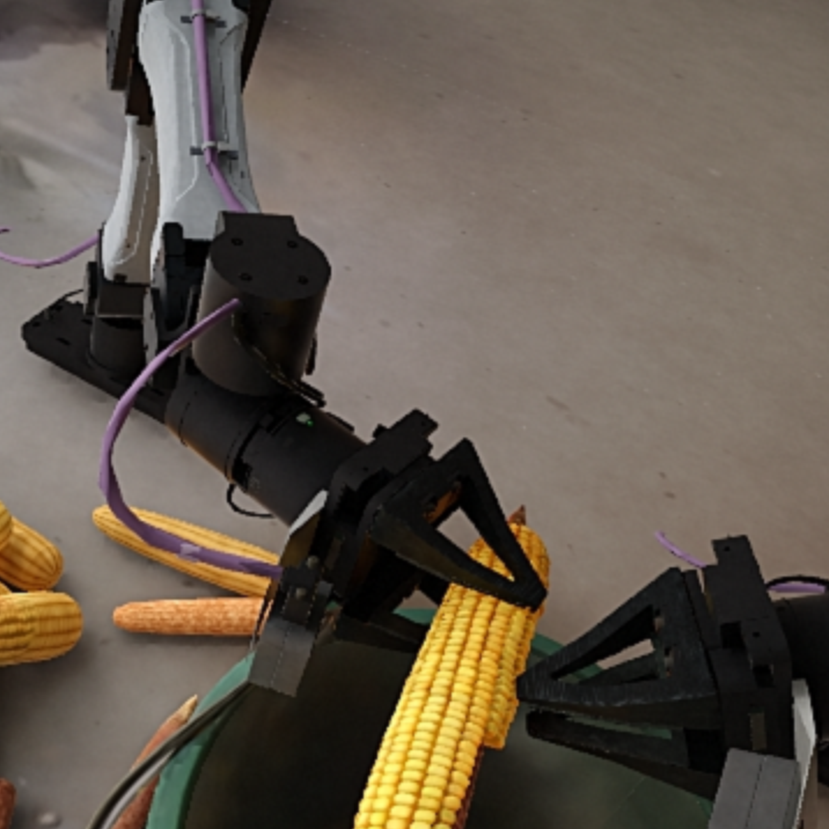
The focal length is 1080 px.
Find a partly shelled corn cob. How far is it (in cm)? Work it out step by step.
Pixel: (436, 725)
Endpoints: (386, 732), (479, 767)
Size in the image = √((479 − 386)² + (767 − 732)²) = 99 px
True size ≈ 4.0 cm
Distance from the camera = focal length × true size ÷ size in the image = 1080 × 4.0 ÷ 99 = 43.6 cm
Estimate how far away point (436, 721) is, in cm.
43.1
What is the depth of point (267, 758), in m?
0.638
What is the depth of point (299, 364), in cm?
51.3
